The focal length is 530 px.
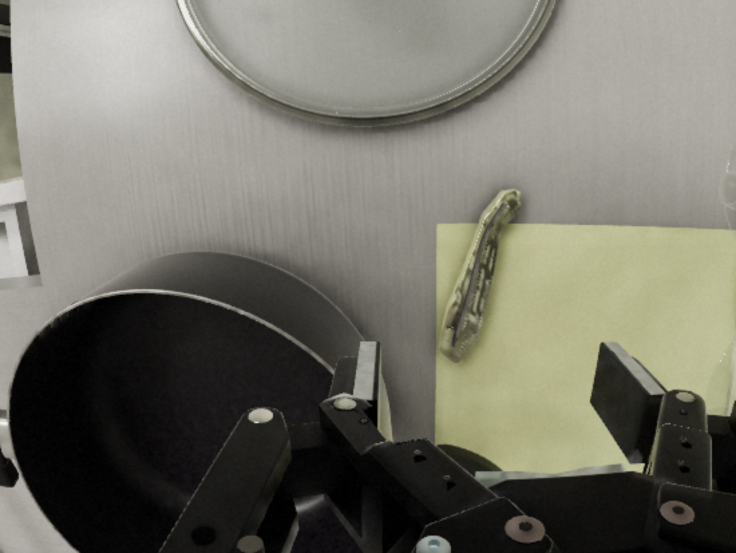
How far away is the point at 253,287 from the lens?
0.872 ft

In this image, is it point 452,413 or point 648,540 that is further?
point 452,413

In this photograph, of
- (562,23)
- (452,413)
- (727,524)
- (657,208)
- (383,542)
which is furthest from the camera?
(452,413)

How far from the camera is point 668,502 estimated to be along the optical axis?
0.219 feet

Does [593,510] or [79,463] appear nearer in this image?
[593,510]

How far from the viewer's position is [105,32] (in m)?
0.29

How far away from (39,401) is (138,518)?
0.415 ft

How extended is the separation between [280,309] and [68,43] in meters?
0.24

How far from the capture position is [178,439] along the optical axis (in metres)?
0.37

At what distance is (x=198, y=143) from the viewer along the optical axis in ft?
1.03

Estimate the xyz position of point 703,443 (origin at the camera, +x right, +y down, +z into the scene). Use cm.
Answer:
(6.6, 3.3, 8.5)

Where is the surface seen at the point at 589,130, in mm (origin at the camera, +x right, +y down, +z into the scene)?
(140, -94, 306)

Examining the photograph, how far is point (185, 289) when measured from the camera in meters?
0.24

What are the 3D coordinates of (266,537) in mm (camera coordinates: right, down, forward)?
(-21, 54, 99)

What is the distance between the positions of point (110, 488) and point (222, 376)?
134 mm

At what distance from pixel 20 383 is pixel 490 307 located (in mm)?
300

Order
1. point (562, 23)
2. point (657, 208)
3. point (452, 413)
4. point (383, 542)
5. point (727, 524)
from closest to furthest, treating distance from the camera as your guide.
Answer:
point (727, 524) < point (383, 542) < point (562, 23) < point (657, 208) < point (452, 413)

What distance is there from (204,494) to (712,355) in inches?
15.75

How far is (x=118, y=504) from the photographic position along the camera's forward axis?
347 mm

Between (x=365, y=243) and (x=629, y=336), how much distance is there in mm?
200

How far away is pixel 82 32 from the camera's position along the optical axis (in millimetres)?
290

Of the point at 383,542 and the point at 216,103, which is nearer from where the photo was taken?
the point at 383,542

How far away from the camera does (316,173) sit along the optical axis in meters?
0.32
